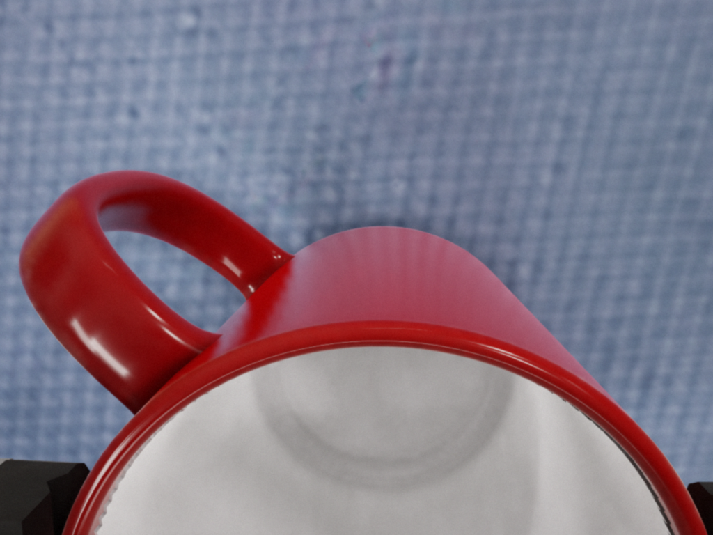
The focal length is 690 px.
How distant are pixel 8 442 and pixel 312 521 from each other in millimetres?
83

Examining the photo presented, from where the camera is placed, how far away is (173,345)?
0.076m

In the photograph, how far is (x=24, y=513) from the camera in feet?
0.252

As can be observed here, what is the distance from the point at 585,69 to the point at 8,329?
0.147 metres

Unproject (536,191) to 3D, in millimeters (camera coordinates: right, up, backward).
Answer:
(40, 17, -154)

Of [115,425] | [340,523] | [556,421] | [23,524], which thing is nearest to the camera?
[23,524]

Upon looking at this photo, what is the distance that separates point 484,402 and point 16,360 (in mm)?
113

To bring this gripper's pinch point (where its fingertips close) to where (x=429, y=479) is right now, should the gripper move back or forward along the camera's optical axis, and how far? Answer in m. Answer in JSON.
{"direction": "forward", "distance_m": 0.066}

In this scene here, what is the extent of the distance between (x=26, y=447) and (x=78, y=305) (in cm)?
11.5

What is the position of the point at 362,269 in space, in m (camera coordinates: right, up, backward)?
(0.001, 0.000, -0.093)

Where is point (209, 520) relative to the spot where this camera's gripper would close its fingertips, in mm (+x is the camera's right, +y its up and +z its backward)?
(-28, -9, -21)

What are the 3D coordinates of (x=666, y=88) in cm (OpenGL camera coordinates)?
(6.7, 3.9, -14.9)

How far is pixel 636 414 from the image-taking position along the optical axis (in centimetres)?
16.3

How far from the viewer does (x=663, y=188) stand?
0.153 meters

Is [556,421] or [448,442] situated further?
[448,442]

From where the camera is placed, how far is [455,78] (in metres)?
0.150

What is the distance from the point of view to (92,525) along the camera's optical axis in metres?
0.070

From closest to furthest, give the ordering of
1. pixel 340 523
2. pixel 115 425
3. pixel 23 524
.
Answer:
pixel 23 524 → pixel 340 523 → pixel 115 425

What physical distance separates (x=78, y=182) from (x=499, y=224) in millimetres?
96

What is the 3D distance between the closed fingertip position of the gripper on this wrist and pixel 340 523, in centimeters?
5.6

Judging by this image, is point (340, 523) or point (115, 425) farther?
point (115, 425)

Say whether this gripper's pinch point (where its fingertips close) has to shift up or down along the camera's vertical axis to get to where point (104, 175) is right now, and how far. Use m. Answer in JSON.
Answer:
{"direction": "up", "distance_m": 0.046}

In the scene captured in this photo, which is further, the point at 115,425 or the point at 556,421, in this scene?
the point at 115,425

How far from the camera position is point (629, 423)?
6.5 cm

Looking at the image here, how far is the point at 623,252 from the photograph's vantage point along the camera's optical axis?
0.512 feet

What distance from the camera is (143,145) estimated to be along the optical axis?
156mm

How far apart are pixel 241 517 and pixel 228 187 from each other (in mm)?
72
